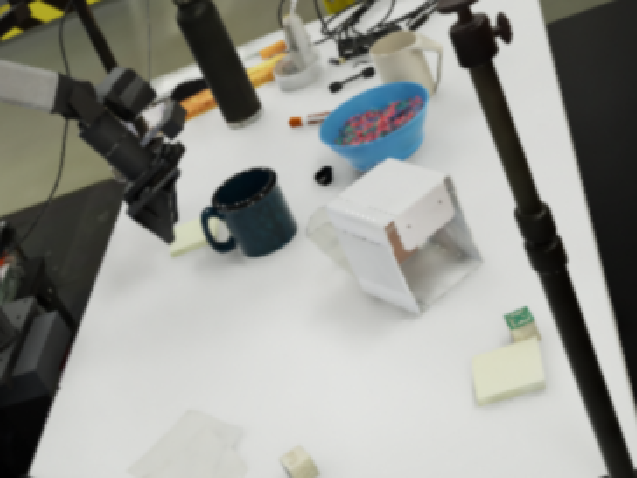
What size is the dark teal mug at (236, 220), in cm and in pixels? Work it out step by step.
True span ≈ 13.1 cm
Endpoints: (204, 234), (286, 199)
Span in the image = √((286 - 204)² + (234 - 199)²) = 89 px
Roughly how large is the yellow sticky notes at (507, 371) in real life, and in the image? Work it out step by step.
True span ≈ 7.6 cm
Endpoints: (474, 381), (542, 362)
Span in the image = √((542 - 474)² + (381 - 362)²) = 71 px
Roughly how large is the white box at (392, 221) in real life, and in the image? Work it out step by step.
True span ≈ 18.0 cm
Endpoints: (357, 180), (450, 290)
Span in the image = √((450 - 357)² + (290 - 180)²) = 144 px
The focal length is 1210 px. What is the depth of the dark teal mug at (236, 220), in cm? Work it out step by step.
Depth = focal length · true span / span in the image = 1210 · 13.1 / 89 = 178.1 cm
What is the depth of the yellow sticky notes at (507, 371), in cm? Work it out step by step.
Depth = focal length · true span / span in the image = 1210 · 7.6 / 71 = 129.5 cm
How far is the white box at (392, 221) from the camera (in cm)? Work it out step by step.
Depth = focal length · true span / span in the image = 1210 · 18.0 / 144 = 151.2 cm
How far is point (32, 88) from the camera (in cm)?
165.1
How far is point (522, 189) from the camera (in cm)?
94.0
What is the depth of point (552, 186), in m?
1.609
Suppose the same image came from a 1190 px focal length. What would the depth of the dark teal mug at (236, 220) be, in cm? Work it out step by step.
Depth = focal length · true span / span in the image = 1190 · 13.1 / 89 = 175.2 cm
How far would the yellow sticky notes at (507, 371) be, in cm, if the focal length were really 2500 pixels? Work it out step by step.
Depth = focal length · true span / span in the image = 2500 · 7.6 / 71 = 267.6 cm
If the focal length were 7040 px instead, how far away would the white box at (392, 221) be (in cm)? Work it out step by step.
Depth = focal length · true span / span in the image = 7040 · 18.0 / 144 = 880.0 cm
